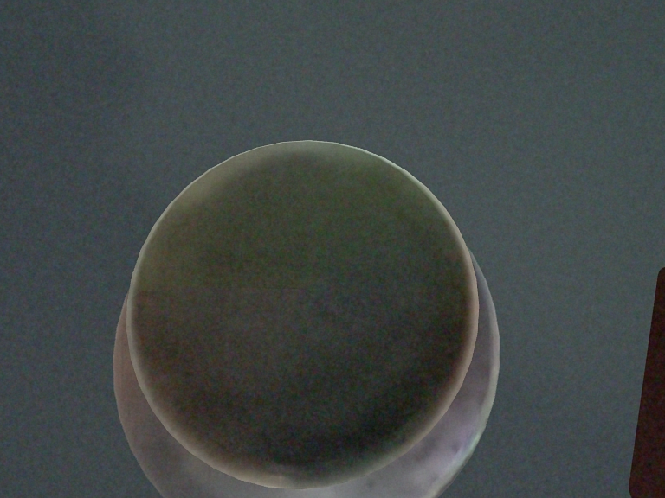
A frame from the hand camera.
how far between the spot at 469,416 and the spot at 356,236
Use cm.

4.9

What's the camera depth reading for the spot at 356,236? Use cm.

7.5

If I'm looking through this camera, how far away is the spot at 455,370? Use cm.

7.7

